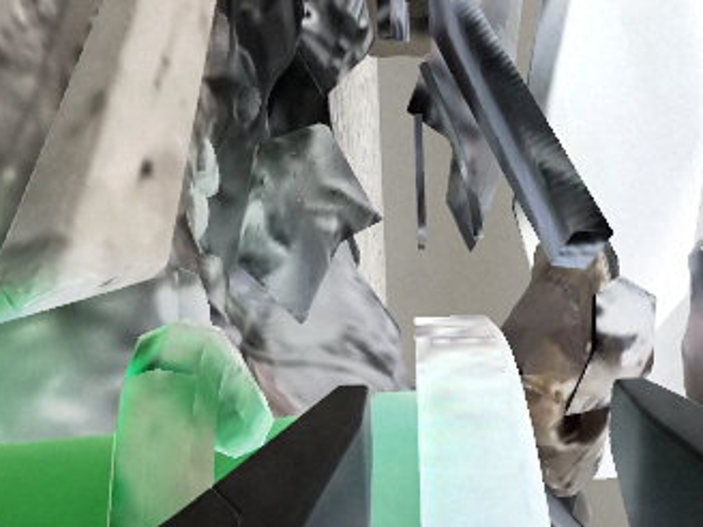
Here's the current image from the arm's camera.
Q: Farther one, the surface at (166, 133) or the surface at (155, 388)?
A: the surface at (166, 133)
Q: What's the distance from my viewpoint to the pale wooden plank at (123, 99) (m)?
A: 0.428 metres
Q: Is the surface at (93, 281) farther from the camera than the surface at (148, 5), or is it the other way around?
A: the surface at (148, 5)
Q: Check whether the distance from the camera to the surface at (189, 16) is below 1.2 metres.
A: yes
Q: When you look at this photo, can you tell me which of the two, the surface at (425, 397) or the surface at (654, 491), is positioned farther away from the camera that took it?
A: the surface at (425, 397)
Q: Give the 3D distance separating the pale wooden plank at (123, 99) and the surface at (148, 5). Answer in m.
A: 0.075 metres
